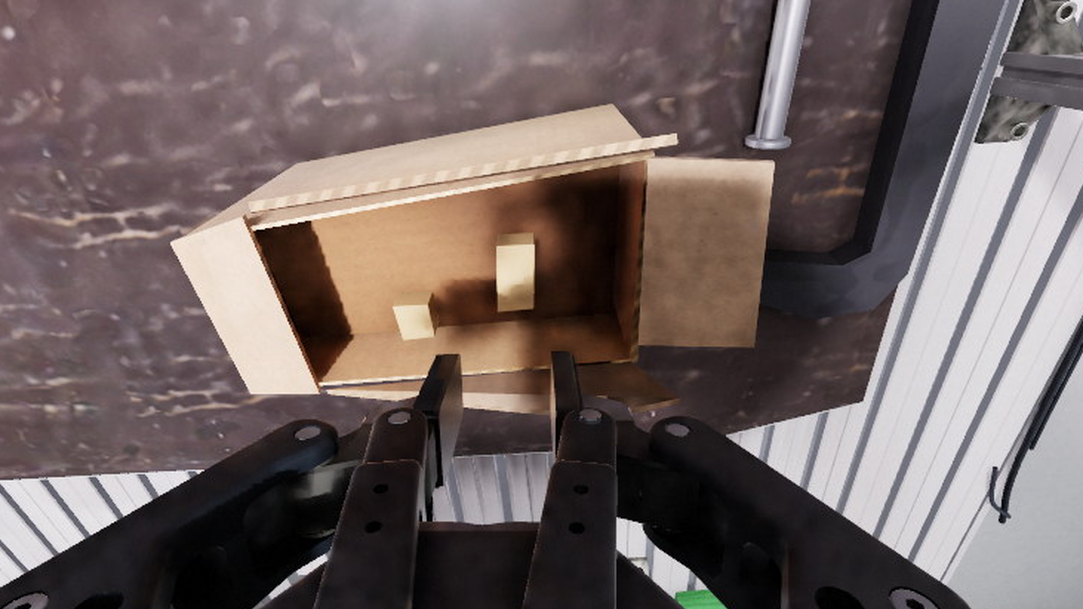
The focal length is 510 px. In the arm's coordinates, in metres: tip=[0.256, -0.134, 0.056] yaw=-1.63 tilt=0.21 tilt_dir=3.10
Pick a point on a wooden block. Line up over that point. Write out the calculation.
Wooden block: pixel (514, 295)
Going straight down, the gripper lands at: (514, 260)
Error right in the image: about -0.001 m
Error up in the image: about -0.018 m
Image right, in the arm's axes = (cos(yaw), sin(yaw)) = (cos(-1.63), sin(-1.63)) = (-0.059, -0.998)
Image up, in the arm's axes = (-sin(yaw), cos(yaw)) = (0.998, -0.059)
Move = error right * image right + error up * image up = -0.001 * (-0.059, -0.998) + (-0.018) * (0.998, -0.059) = (-0.018, 0.002) m
Target = tip + move = (0.256, -0.134) + (-0.018, 0.002) = (0.238, -0.132) m
Length of the move = sqrt((-0.018)^2 + 0.002^2) = 0.018 m
Lined up already (within 0.02 m)? 0.018 < 0.02, so yes
